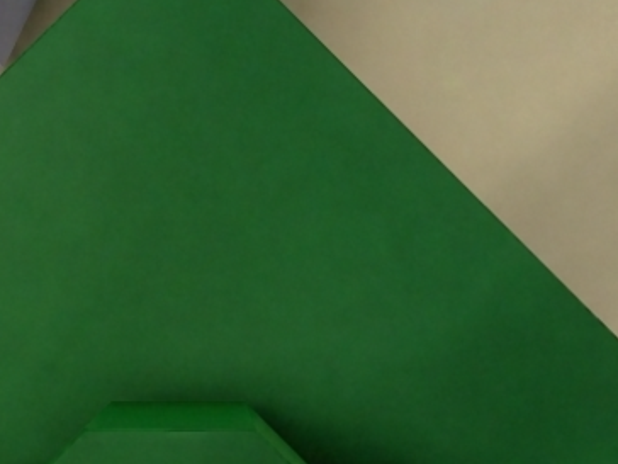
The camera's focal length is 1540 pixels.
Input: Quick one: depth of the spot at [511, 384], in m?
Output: 0.155 metres
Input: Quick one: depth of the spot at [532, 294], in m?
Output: 0.155 metres
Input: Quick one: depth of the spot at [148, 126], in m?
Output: 0.153 metres
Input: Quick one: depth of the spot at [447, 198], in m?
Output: 0.155 metres
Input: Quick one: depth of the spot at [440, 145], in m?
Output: 0.366 metres
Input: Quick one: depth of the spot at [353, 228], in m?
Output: 0.154 metres
